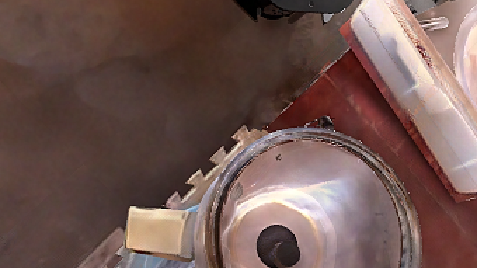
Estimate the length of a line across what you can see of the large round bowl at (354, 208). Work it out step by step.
Real span ≈ 27.1 cm
Opposite edges: (218, 239), (402, 239)
Span in pixels = 402 - 218 = 184 px
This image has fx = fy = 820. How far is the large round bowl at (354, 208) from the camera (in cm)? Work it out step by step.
Depth = focal length × real span / span in pixels = 820 × 27.1 / 184 = 120.8 cm
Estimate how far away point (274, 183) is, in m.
1.241
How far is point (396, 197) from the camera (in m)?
1.206
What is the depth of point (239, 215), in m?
1.241
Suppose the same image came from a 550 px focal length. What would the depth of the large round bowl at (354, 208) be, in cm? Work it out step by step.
Depth = focal length × real span / span in pixels = 550 × 27.1 / 184 = 81.0 cm
